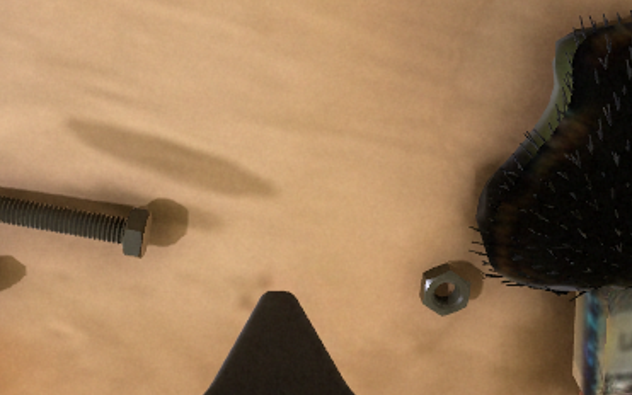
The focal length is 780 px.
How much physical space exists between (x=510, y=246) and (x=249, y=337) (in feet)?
0.239

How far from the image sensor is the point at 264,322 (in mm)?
102

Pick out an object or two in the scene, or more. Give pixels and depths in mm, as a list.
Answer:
- hex nut (438,303): 173 mm
- brush (609,171): 139 mm

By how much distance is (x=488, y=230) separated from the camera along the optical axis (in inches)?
6.15

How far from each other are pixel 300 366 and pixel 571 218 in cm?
7.5

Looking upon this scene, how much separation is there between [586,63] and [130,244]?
94mm

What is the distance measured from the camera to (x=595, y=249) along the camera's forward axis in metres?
0.146

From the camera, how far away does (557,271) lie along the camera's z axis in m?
0.151

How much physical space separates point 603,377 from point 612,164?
0.049m

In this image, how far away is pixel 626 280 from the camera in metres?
0.149

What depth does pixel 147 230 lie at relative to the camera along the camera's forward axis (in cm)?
16.2

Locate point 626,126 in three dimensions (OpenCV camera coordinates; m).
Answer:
(0.053, -0.012, 0.137)

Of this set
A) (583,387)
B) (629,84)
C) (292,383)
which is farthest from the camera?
(583,387)

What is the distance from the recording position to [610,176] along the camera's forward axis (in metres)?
0.139

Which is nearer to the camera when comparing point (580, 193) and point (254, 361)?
point (254, 361)

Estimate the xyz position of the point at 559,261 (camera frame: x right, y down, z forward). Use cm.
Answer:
(4.6, 1.2, 15.0)

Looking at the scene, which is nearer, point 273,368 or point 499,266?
point 273,368

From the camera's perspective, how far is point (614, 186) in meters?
0.139
